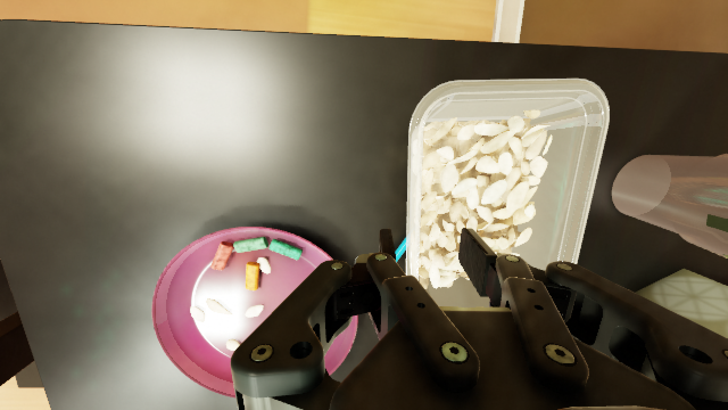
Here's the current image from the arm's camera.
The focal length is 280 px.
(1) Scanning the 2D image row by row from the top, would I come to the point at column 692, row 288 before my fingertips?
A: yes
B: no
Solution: B
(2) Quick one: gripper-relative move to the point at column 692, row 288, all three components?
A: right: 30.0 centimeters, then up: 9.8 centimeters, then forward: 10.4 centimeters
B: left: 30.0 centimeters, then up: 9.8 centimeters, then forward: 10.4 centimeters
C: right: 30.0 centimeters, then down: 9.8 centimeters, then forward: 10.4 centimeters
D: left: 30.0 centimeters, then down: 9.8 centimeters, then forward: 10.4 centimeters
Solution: C
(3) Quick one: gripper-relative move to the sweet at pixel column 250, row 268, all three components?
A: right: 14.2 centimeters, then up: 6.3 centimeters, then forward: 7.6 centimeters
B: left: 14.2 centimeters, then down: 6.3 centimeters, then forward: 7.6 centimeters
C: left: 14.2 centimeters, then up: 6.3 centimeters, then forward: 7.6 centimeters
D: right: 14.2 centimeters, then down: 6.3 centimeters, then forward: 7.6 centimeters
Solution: B
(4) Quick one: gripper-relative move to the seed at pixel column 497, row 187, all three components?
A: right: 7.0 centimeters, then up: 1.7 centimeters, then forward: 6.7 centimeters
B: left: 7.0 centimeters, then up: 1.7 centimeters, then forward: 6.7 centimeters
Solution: A
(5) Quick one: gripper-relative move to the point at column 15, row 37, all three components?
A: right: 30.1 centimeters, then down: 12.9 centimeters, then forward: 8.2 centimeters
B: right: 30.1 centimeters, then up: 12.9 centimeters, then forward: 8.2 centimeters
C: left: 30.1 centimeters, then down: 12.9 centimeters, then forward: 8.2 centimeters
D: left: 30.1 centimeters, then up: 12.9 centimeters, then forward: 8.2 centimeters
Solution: D
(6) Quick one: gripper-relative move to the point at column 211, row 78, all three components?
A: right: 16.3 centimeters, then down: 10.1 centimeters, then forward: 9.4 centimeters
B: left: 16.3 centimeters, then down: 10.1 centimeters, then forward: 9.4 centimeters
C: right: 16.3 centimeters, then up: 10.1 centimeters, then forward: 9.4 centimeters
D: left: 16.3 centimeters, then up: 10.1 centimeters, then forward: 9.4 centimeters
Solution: D
